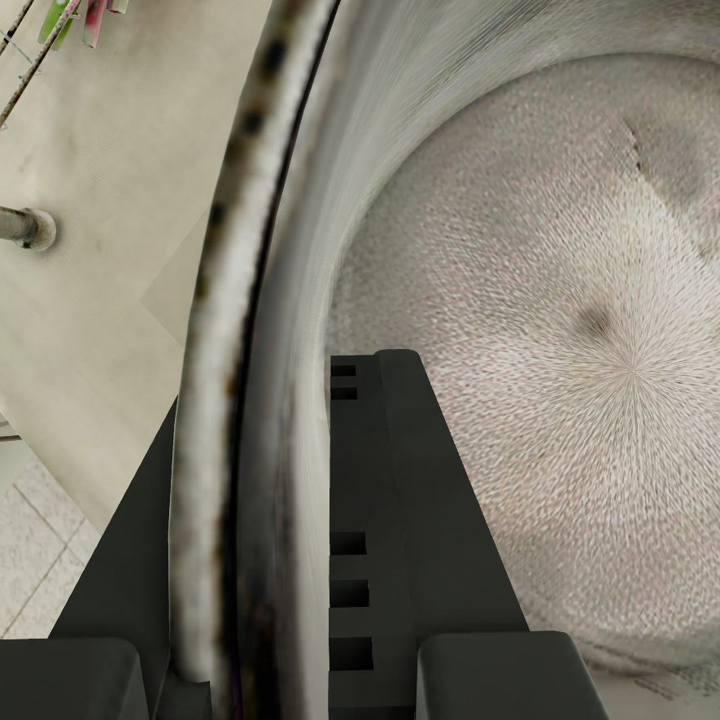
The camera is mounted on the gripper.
Find the distance between the metal dish rack at pixel x=6, y=112 and the camera.
A: 8.2 in B: 13.9 in
B
is the surface at x=636, y=386 further away than 10 in from cam
A: No B: Yes
A
As seen in the photo, which lies farther from the camera: the surface at x=475, y=608 or the surface at x=608, y=309?
A: the surface at x=475, y=608 B: the surface at x=608, y=309
B
Now find how far the surface at x=418, y=286 is from the surface at x=636, y=386.
A: 20.3 in B: 9.3 in C: 1.9 in D: 4.2 in
C
Give the 3D distance separating the metal dish rack at pixel x=6, y=112 and the surface at x=641, y=20.
A: 11.8 in B: 25.5 in
A
Please report the distance between the lens and the surface at x=641, y=20.
A: 9.7 in B: 5.7 in
B
